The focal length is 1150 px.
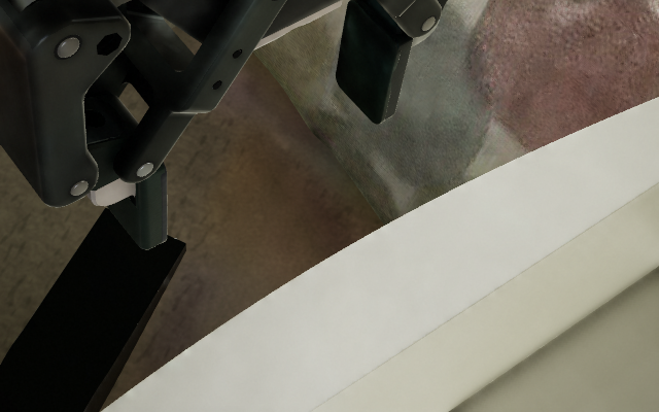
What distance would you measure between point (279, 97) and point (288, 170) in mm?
85

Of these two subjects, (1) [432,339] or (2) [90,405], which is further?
(2) [90,405]

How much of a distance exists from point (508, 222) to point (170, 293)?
71.2 centimetres

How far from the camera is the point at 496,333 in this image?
40.4 centimetres

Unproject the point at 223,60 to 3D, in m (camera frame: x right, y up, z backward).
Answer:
(-0.023, 0.032, -0.255)

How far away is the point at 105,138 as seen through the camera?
10.57 inches

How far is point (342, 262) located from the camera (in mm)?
346

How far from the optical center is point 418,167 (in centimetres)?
78.4

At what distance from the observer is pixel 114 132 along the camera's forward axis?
10.67 inches

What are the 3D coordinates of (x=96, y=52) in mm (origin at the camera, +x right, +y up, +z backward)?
(-47, 31, -231)

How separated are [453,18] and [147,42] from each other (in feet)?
1.652

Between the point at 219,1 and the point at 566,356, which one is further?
the point at 566,356

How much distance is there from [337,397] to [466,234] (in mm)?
66

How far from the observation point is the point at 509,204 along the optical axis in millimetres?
361

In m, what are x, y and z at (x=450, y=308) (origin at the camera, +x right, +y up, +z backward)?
(0.036, -0.031, -0.342)

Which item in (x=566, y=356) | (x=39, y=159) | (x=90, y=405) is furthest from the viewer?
(x=90, y=405)

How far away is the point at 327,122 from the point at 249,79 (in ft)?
1.044

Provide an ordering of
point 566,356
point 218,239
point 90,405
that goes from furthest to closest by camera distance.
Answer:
1. point 218,239
2. point 90,405
3. point 566,356

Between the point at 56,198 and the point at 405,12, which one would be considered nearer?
the point at 56,198

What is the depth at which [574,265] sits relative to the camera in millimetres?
392

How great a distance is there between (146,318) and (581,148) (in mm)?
592

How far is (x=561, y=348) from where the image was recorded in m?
0.495

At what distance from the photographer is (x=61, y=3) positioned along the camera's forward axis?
0.223 meters
